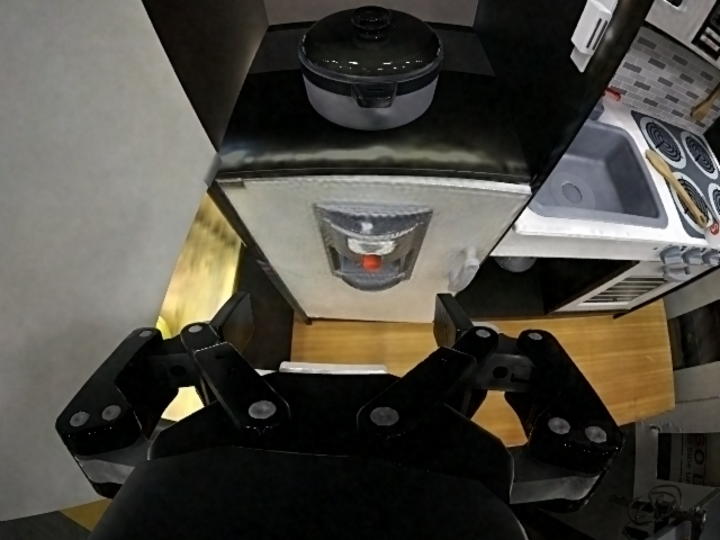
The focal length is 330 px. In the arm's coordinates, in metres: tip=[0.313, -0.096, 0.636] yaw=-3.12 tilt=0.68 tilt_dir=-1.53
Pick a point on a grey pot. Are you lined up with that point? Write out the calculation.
Grey pot: pixel (393, 106)
Going straight down, the gripper lands at: (361, 375)
Error right in the picture ≈ 0.035 m
Error up in the picture ≈ 0.162 m
Picture right, in the arm's axes = (cos(yaw), sin(yaw)) = (cos(-3.12), sin(-3.12)) = (-1.000, -0.022)
Picture up, in the arm's axes = (-sin(yaw), cos(yaw)) = (0.022, -1.000)
Move = error right × picture right + error up × picture up = 0.035 × (-1.000, -0.022) + 0.162 × (0.022, -1.000) = (-0.031, -0.163) m
New position = tip + move = (0.313, -0.096) + (-0.031, -0.163) = (0.282, -0.259) m
Distance to move = √((-0.031)² + (-0.163)²) = 0.166 m
Lined up (within 0.02 m)? 0.166 ≥ 0.02, so no
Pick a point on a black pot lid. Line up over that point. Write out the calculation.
Black pot lid: pixel (395, 56)
Going straight down, the gripper lands at: (361, 375)
Error right in the picture ≈ 0.035 m
Error up in the picture ≈ 0.174 m
Picture right, in the arm's axes = (cos(yaw), sin(yaw)) = (cos(-3.12), sin(-3.12)) = (-1.000, -0.022)
Picture up, in the arm's axes = (-sin(yaw), cos(yaw)) = (0.022, -1.000)
Move = error right × picture right + error up × picture up = 0.035 × (-1.000, -0.022) + 0.174 × (0.022, -1.000) = (-0.031, -0.175) m
New position = tip + move = (0.313, -0.096) + (-0.031, -0.175) = (0.282, -0.271) m
Distance to move = √((-0.031)² + (-0.175)²) = 0.178 m
Lined up before the move (within 0.02 m)? 0.178 ≥ 0.02, so no
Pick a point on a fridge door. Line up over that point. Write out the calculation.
Fridge door: pixel (327, 231)
Going straight down, the gripper lands at: (361, 375)
Error right in the picture ≈ -0.027 m
Error up in the picture ≈ 0.118 m
Picture right, in the arm's axes = (cos(yaw), sin(yaw)) = (cos(-3.12), sin(-3.12)) = (-1.000, -0.022)
Picture up, in the arm's axes = (-sin(yaw), cos(yaw)) = (0.022, -1.000)
Move = error right × picture right + error up × picture up = -0.027 × (-1.000, -0.022) + 0.118 × (0.022, -1.000) = (0.030, -0.117) m
New position = tip + move = (0.313, -0.096) + (0.030, -0.117) = (0.343, -0.213) m
Distance to move = √(0.030² + (-0.117)²) = 0.121 m
Lined up before the move (within 0.02 m)? 0.121 ≥ 0.02, so no
